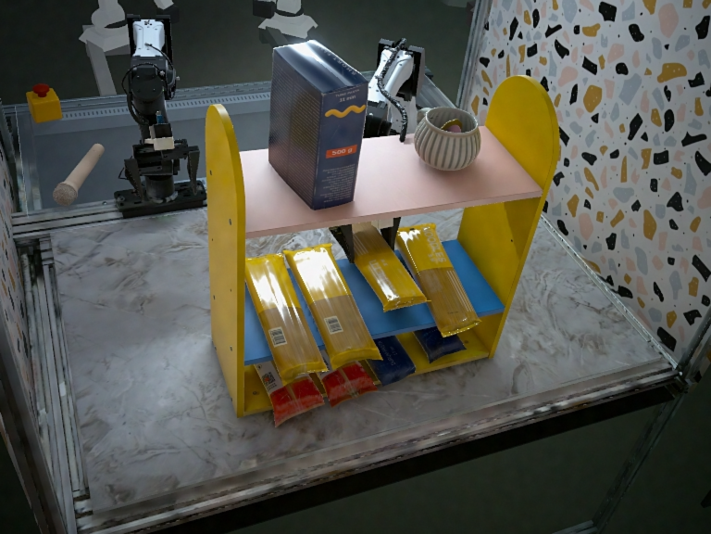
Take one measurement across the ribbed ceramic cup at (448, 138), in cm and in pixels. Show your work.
Actual size ≈ 10.6 cm
Endpoints: (414, 138), (481, 138)
Apparent size = 481 − 414 = 67 px
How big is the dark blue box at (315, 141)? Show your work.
Actual size ≈ 23.0 cm
Endpoints: (311, 209), (322, 45)
Apparent size = √((322 − 311)² + (209 − 45)²) = 164 px
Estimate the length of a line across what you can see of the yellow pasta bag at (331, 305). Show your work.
Actual size ≈ 8.0 cm
Endpoints: (311, 314), (352, 296)
Apparent size = √((352 − 311)² + (314 − 296)²) = 45 px
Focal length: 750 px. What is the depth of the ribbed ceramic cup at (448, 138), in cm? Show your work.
Distance = focal length × actual size / apparent size = 750 × 10.6 / 67 = 118.7 cm
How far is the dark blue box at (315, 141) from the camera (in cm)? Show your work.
Distance = focal length × actual size / apparent size = 750 × 23.0 / 164 = 105.2 cm
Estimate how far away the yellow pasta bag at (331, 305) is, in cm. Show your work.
Distance = focal length × actual size / apparent size = 750 × 8.0 / 45 = 133.3 cm
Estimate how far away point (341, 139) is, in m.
1.033
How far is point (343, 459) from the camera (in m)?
1.287
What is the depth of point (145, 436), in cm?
125.9
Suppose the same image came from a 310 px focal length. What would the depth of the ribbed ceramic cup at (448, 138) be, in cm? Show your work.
Distance = focal length × actual size / apparent size = 310 × 10.6 / 67 = 49.0 cm
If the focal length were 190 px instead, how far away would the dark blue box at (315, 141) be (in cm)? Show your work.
Distance = focal length × actual size / apparent size = 190 × 23.0 / 164 = 26.6 cm
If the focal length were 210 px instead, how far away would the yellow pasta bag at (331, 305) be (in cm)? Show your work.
Distance = focal length × actual size / apparent size = 210 × 8.0 / 45 = 37.3 cm
